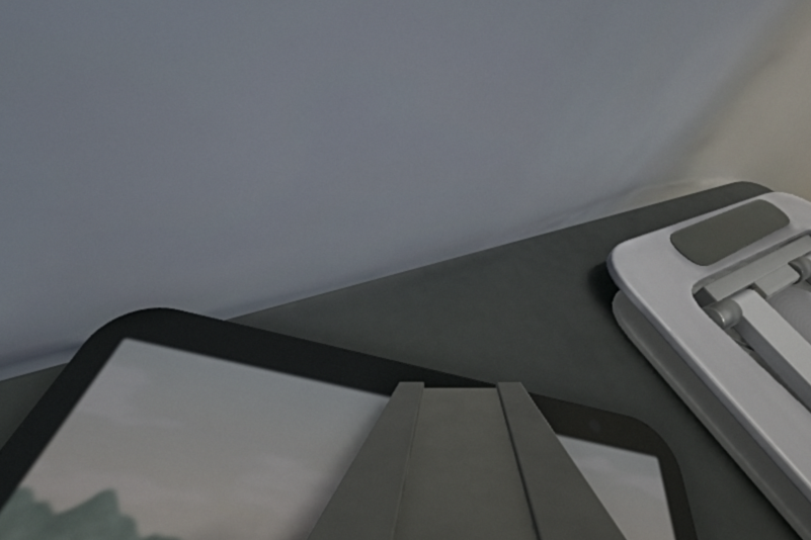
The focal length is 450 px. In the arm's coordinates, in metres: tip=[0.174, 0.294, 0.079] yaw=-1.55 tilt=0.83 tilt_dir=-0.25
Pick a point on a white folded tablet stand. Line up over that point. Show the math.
White folded tablet stand: at (808, 420)
Going straight down, the gripper lands at: (441, 470)
Offset right in the picture ≈ 0.094 m
Offset up in the picture ≈ 0.018 m
Picture right, in the arm's axes = (cos(yaw), sin(yaw)) = (cos(-1.55), sin(-1.55)) = (0.021, -1.000)
Picture up, in the arm's axes = (-sin(yaw), cos(yaw)) = (1.000, 0.021)
Move = offset right · picture right + offset up · picture up = 0.094 · (0.021, -1.000) + 0.018 · (1.000, 0.021) = (0.020, -0.094) m
Goal = tip + move = (0.174, 0.294) + (0.020, -0.094) = (0.194, 0.200) m
Length of the move = √(0.020² + (-0.094)²) = 0.096 m
Lined up before moving (within 0.02 m)? 0.096 ≥ 0.02, so no
